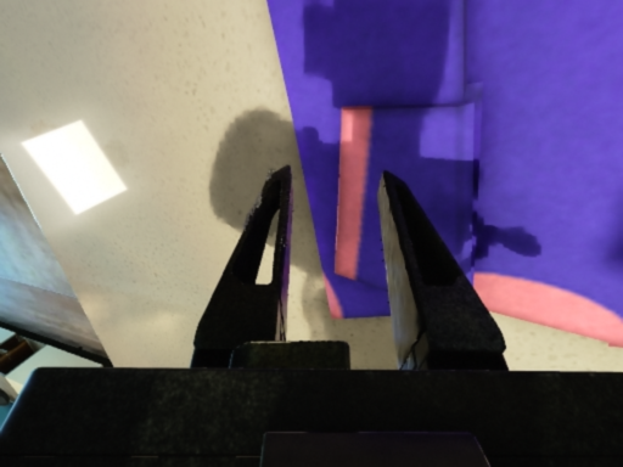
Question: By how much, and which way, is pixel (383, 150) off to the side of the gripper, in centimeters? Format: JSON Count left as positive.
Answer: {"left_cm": -2.6}

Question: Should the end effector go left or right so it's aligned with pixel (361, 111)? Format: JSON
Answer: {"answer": "right"}

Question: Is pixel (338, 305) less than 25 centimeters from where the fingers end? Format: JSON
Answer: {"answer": true}

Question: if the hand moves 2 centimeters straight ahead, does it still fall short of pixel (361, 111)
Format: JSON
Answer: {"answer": true}

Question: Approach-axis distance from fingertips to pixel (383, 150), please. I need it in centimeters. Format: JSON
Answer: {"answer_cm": 4.3}

